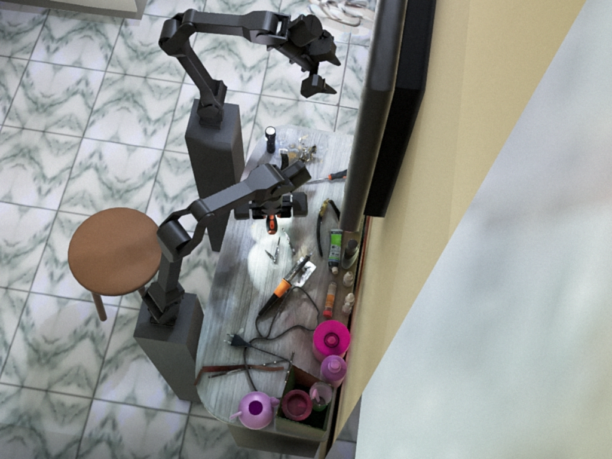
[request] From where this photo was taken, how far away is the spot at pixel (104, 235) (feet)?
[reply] 8ft
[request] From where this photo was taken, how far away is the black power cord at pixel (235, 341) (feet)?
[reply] 6ft
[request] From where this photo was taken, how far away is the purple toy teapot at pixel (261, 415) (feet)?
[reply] 5ft
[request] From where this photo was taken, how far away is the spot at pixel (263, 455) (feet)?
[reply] 8ft
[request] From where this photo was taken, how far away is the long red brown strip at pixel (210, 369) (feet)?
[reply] 6ft
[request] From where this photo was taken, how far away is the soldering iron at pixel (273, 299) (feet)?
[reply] 6ft
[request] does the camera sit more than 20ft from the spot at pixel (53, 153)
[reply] no
